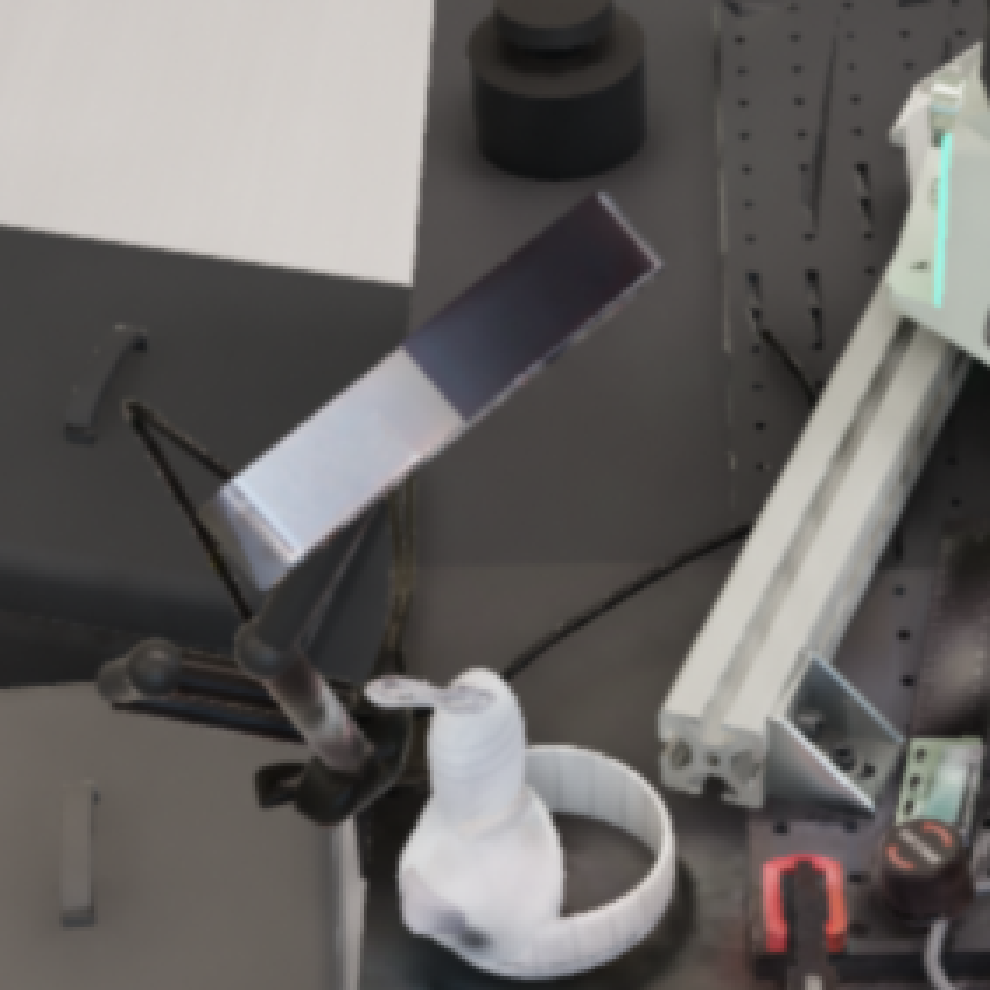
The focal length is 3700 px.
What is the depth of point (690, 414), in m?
1.537
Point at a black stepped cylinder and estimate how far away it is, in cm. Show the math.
Location: (564, 22)
Edge pixels: (469, 71), (646, 71)
Span in pixels = 646 - 469 = 177 px
True span ~ 7.8 cm
Depth = focal length * true span / span in pixels = 3700 * 7.8 / 177 = 163.1 cm
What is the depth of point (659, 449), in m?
1.522
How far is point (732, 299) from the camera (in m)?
1.573
